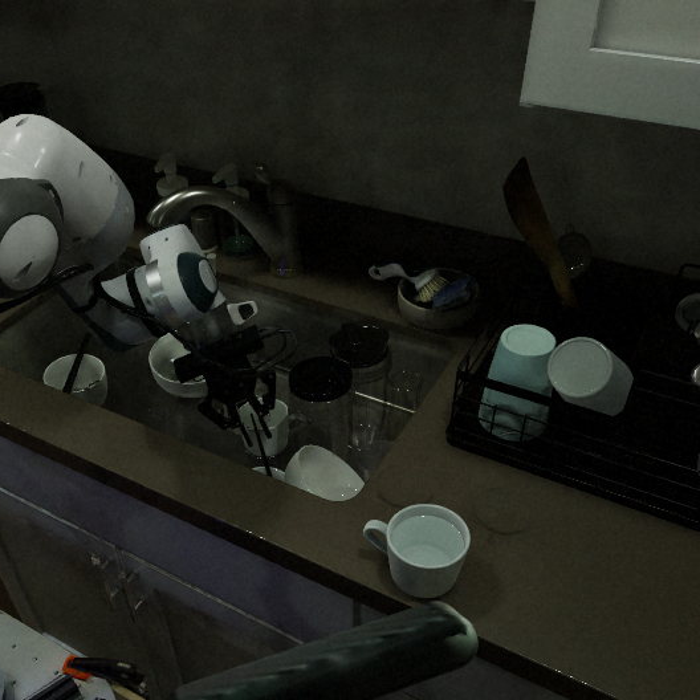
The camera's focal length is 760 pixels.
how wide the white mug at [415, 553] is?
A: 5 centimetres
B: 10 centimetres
B
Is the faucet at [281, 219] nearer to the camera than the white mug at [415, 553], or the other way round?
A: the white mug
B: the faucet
A
